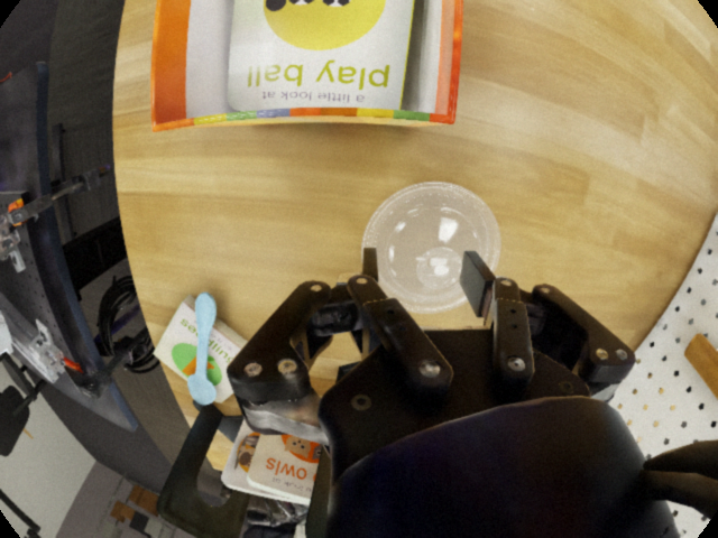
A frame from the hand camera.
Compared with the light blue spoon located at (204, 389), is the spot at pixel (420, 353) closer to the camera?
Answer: Yes
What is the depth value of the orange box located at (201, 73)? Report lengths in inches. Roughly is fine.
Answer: 4in
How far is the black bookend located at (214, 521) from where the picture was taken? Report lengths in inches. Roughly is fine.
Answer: 8in
